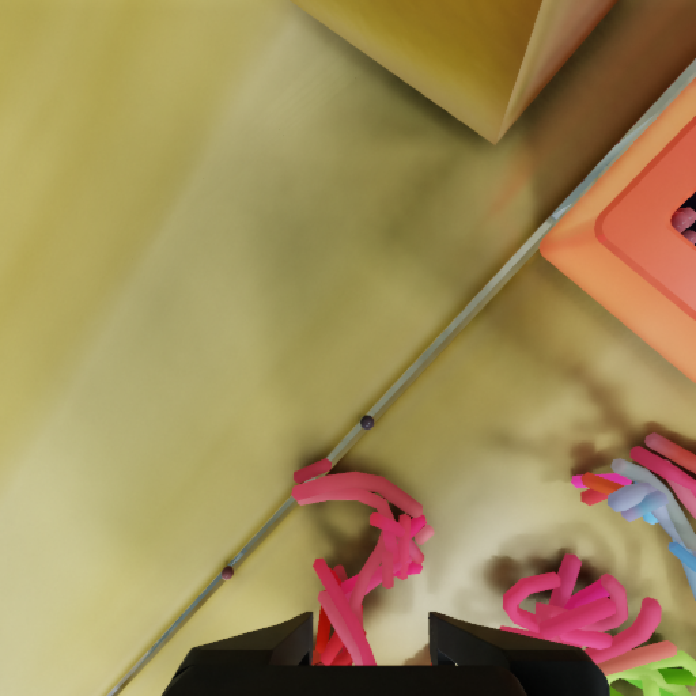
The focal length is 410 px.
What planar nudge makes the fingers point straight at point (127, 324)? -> 10.4 cm left and 11.8 cm up
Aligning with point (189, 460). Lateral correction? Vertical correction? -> 7.9 cm left and 5.9 cm up
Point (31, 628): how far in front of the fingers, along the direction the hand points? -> 7.9 cm
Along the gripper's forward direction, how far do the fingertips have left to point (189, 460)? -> 2.2 cm
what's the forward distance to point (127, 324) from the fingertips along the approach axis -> 1.1 cm
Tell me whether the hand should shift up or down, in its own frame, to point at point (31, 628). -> down
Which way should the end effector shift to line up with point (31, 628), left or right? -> left
